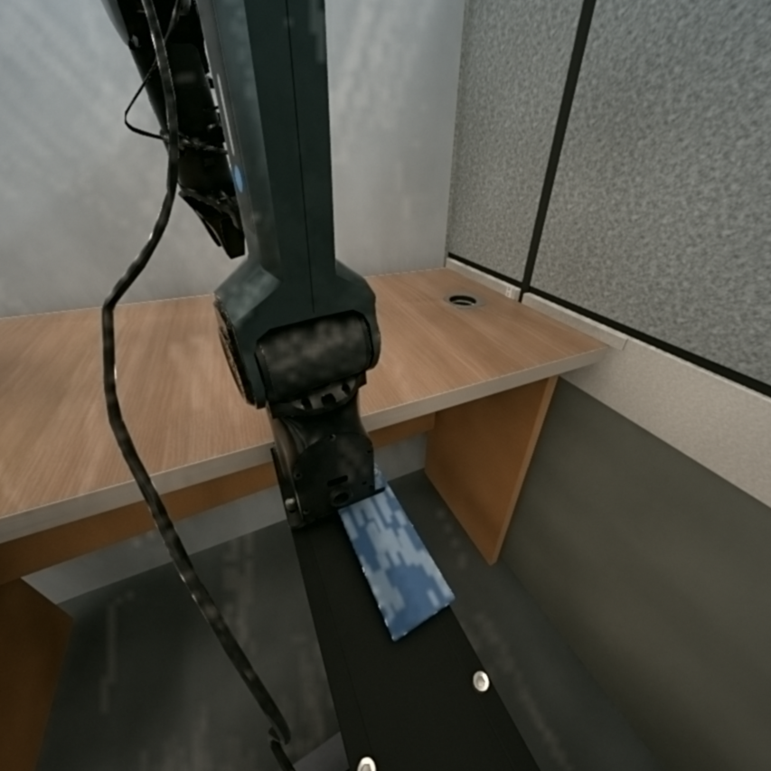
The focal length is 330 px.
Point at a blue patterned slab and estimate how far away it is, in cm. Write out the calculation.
Position in the image: (400, 578)
Opposite edges: (356, 503), (425, 620)
Span in pixels = √((425 - 356)² + (620 - 503)²) = 136 px
Actual span ≈ 9.4 cm
Distance = focal length · actual span / span in pixels = 330 · 9.4 / 136 = 22.8 cm
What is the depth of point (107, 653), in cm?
76.0
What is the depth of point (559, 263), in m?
0.563
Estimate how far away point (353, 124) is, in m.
0.594
